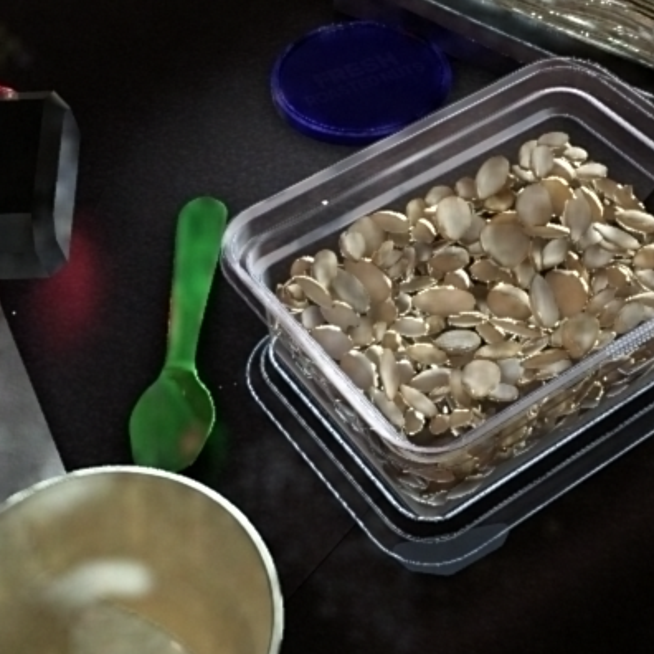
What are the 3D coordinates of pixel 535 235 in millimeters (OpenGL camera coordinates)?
(81, 36, -510)

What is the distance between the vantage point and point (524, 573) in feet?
1.557

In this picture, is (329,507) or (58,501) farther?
(329,507)

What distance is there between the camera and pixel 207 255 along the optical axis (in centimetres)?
57.4

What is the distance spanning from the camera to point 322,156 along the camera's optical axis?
0.622m

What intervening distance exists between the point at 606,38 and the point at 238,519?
303 mm

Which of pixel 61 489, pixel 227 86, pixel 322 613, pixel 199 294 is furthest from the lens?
pixel 227 86

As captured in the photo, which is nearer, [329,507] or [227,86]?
[329,507]

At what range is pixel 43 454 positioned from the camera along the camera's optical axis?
20.29 inches

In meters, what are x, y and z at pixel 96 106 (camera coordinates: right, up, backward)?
(-0.116, 0.111, -0.655)

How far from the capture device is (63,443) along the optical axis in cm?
52.3

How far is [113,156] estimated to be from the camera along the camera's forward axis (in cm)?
63.1

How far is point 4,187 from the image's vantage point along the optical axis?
415mm

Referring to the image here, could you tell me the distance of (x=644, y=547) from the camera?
0.479m

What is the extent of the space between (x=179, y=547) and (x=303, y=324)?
0.096m

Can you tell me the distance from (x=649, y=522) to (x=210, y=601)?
0.531 ft

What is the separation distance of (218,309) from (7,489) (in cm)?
11.8
